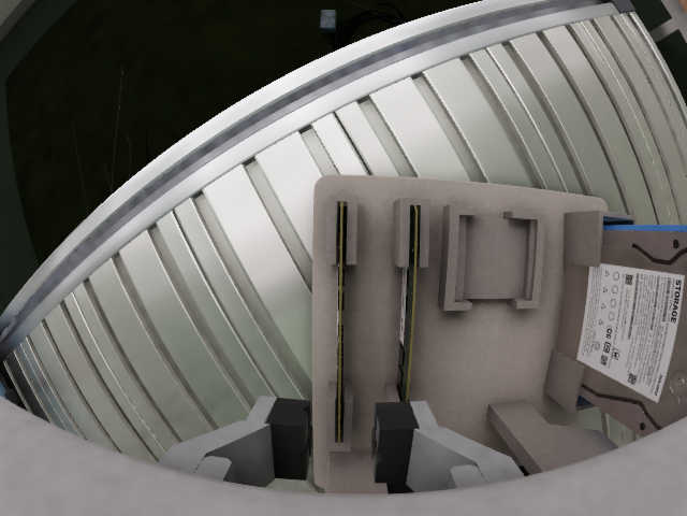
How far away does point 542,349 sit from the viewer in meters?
0.187

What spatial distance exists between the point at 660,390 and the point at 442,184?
166mm

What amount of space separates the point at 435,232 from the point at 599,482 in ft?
0.530

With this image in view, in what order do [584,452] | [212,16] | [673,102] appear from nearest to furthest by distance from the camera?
[584,452], [673,102], [212,16]

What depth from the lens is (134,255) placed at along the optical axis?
0.191 meters

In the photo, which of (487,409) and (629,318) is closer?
(629,318)

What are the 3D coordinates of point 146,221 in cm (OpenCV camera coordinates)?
(-13.2, -2.4, 18.9)

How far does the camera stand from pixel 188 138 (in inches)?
7.27

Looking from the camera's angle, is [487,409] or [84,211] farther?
[84,211]

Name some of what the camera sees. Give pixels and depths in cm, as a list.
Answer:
- ram stick [340, 277]: 15.3 cm

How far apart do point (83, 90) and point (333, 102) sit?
1408 mm

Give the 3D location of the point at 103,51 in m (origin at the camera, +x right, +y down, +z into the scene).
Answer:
(-0.993, -0.855, 0.884)

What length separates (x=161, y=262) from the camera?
191mm

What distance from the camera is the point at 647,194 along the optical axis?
0.600 feet

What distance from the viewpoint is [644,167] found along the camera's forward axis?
0.182m

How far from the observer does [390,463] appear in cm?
6.8

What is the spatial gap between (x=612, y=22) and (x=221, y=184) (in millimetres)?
374

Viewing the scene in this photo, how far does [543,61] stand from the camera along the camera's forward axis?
6.98 inches
